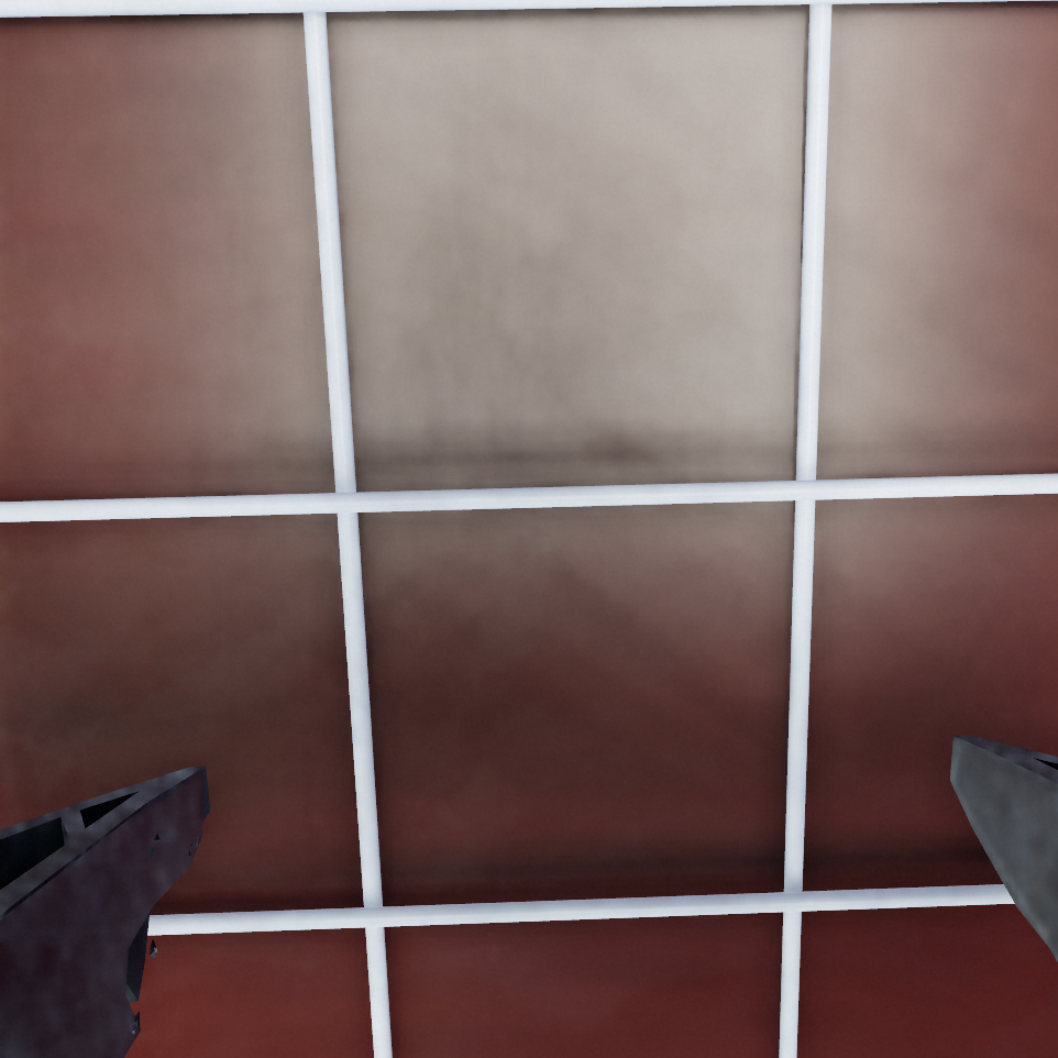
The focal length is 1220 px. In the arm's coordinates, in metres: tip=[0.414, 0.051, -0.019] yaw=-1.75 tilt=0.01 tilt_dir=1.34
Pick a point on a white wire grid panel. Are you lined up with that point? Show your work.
White wire grid panel: pixel (229, 2)
Spot straight below the gripper: (572, 655)
Offset right in the picture: about -0.032 m
Offset up in the picture: about 0.068 m
Picture right, in the arm's axes = (cos(yaw), sin(yaw)) = (cos(-1.75), sin(-1.75)) = (-0.178, -0.984)
Picture up, in the arm's axes = (-sin(yaw), cos(yaw)) = (0.984, -0.178)
Move = offset right * picture right + offset up * picture up = -0.032 * (-0.178, -0.984) + 0.068 * (0.984, -0.178) = (0.073, 0.019) m
Goal = tip + move = (0.414, 0.051) + (0.073, 0.019) = (0.487, 0.070) m
Length of the move = sqrt(0.073^2 + 0.019^2) = 0.075 m
Lined up (within 0.02 m)? 0.075 >= 0.02, so no
